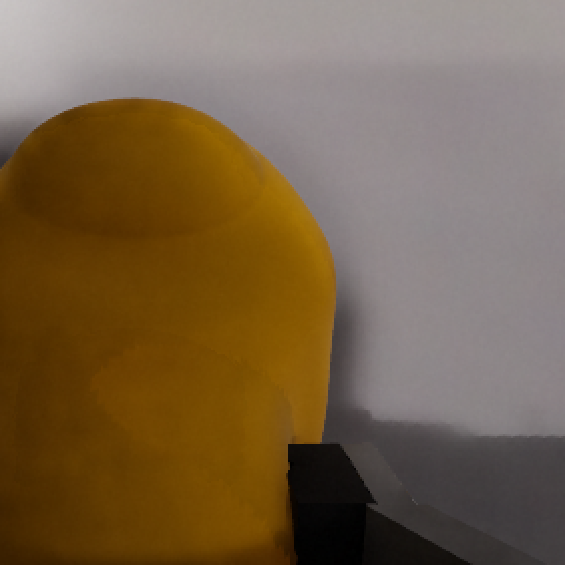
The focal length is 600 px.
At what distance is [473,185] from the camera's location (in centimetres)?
12.9

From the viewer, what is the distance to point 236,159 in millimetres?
81

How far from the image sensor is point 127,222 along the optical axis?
0.249 ft

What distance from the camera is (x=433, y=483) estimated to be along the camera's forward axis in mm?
143

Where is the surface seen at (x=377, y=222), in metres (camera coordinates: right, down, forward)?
(0.017, -0.013, 0.126)

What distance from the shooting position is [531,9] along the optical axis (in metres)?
0.123

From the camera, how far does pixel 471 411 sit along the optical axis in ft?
0.462

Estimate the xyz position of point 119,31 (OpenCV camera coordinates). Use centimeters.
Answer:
(-3.2, -4.8, 10.6)

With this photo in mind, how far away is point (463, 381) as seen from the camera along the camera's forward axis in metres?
0.139

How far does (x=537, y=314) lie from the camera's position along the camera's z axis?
139 millimetres

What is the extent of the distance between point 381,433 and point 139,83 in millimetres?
89

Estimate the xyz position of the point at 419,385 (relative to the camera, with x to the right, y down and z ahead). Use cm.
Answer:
(2.7, 2.1, 13.7)

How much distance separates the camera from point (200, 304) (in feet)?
0.271
